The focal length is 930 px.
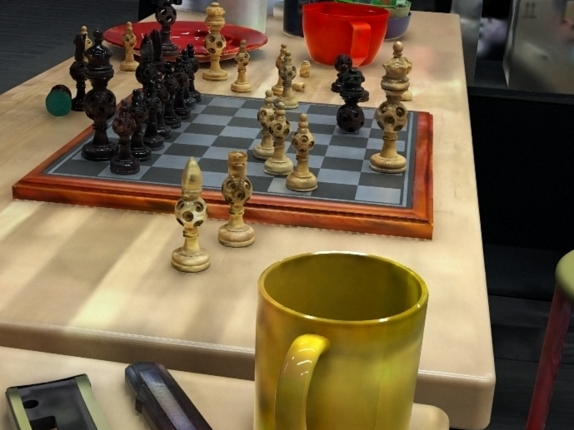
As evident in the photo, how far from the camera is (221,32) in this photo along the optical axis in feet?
5.114

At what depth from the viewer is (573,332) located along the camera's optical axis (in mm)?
2542

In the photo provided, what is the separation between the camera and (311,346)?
0.420 metres

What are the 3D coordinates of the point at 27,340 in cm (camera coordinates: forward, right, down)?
(63.2, -17.5, 8.5)

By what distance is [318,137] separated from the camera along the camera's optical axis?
1.003 m

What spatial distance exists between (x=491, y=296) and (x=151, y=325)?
7.144 ft

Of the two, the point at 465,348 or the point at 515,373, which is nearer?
the point at 465,348

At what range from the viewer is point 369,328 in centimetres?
43.7

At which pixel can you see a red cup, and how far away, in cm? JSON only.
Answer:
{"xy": [362, 38], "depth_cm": 137.6}

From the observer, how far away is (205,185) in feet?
2.770

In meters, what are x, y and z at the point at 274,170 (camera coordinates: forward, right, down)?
(0.877, -0.012, -0.042)

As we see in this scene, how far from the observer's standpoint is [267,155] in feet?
3.009

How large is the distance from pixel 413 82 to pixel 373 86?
0.073m

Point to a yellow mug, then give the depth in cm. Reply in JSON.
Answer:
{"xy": [327, 333], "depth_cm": 43.8}

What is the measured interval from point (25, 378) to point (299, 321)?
0.696ft

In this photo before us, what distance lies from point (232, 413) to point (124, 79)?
32.77 inches

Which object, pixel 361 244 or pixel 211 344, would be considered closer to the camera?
pixel 211 344

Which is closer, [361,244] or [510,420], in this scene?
[361,244]

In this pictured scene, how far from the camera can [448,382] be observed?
0.593 metres
